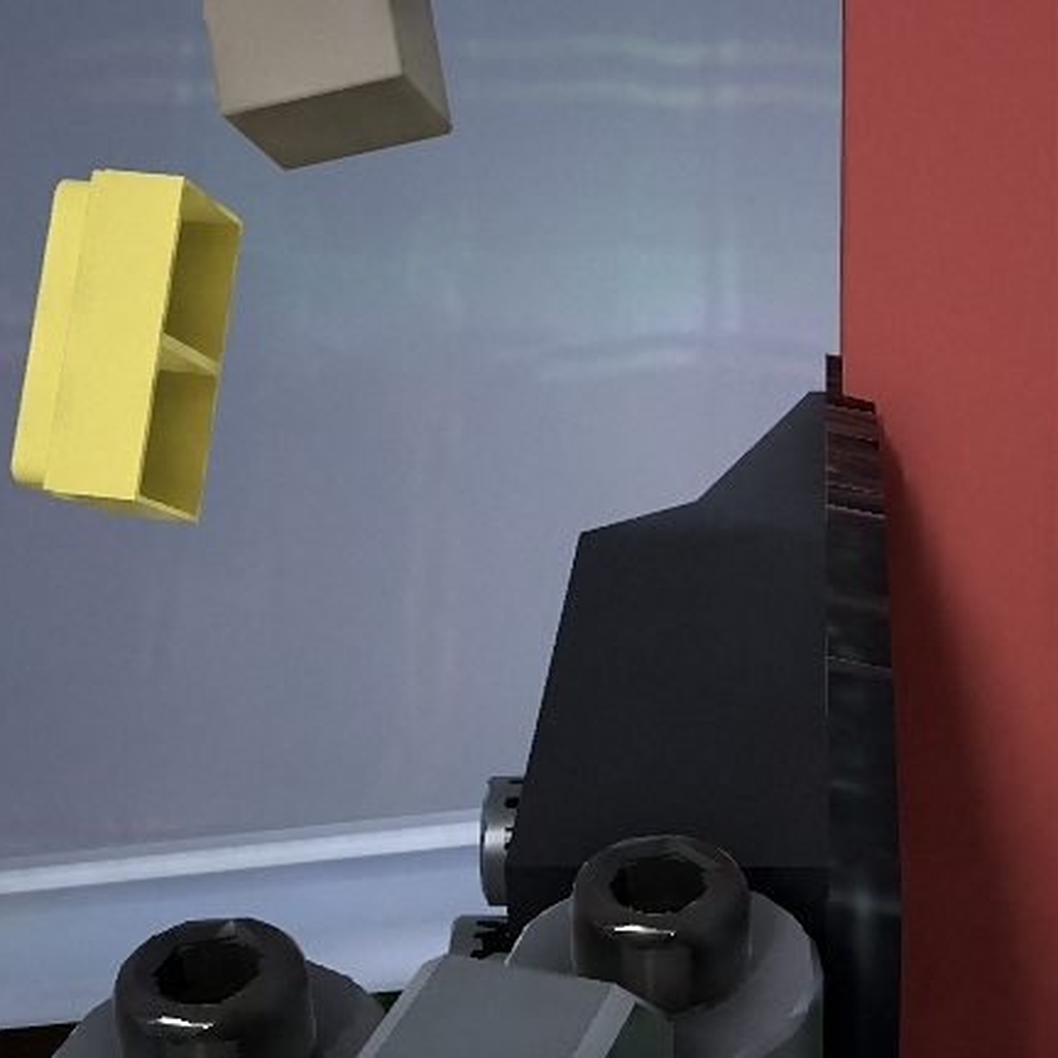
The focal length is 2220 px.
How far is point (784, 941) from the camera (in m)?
0.070
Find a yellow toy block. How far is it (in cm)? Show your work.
Pixel: (150, 268)
Edges: (101, 509), (152, 174)
Apparent size = sqrt((152 - 101)^2 + (509 - 174)^2) = 339 px
Actual size ≈ 4.6 cm
Distance = focal length * actual size / apparent size = 2220 * 4.6 / 339 = 30.1 cm
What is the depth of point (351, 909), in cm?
17.8
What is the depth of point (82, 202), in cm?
30.4
